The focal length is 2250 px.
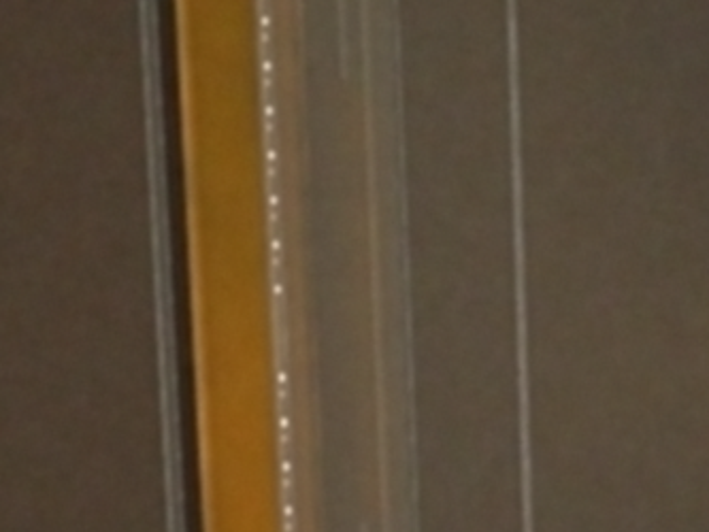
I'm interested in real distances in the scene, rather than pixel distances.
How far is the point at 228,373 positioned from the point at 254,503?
12mm

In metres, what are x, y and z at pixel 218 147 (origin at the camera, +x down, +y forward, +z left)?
(-0.010, 0.197, 0.012)

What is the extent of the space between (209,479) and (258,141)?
0.100 feet

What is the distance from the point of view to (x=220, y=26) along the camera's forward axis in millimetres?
196

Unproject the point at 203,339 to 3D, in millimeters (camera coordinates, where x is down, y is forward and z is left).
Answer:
(7, 199, 13)

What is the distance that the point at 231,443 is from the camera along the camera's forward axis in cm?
20.0

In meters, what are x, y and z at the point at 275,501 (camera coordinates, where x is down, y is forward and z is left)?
(0.021, 0.201, 0.007)

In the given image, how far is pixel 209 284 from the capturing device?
7.82 inches

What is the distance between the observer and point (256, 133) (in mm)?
197

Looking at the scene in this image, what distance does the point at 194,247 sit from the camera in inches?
7.82

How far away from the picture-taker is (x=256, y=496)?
0.658ft

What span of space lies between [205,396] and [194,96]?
0.027m

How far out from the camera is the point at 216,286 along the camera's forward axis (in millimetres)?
199

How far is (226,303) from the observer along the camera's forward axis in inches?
7.83

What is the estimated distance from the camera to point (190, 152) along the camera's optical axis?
0.198m
